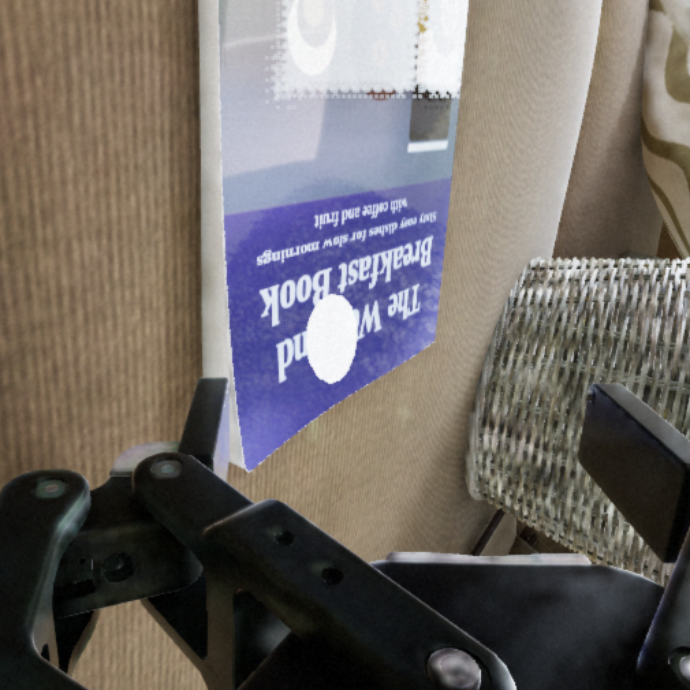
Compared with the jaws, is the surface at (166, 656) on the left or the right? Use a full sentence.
Relative to the gripper, the surface at (166, 656) is on the left.

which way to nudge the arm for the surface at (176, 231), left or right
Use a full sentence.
Relative to the end effector, the surface at (176, 231) falls on the left.

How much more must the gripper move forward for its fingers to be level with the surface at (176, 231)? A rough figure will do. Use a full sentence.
The fingertips would come level with the surface at (176, 231) after a forward move of 3 cm.

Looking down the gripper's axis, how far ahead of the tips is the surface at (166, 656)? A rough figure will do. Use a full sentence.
Depth-wise, along the approach, the surface at (166, 656) lies in front of the fingers by 2 cm.

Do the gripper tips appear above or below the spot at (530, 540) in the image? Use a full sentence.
In the image, the gripper tips are above the spot at (530, 540).

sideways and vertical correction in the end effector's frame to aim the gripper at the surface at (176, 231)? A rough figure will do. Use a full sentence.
The alignment correction needed for the surface at (176, 231) in the gripper's frame is 6 cm left and 4 cm up.

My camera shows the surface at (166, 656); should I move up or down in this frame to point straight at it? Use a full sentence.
Aiming the end effector at the surface at (166, 656) requires, in the camera image, a move down.

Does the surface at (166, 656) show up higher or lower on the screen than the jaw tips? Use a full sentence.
The surface at (166, 656) is lower in the shot.

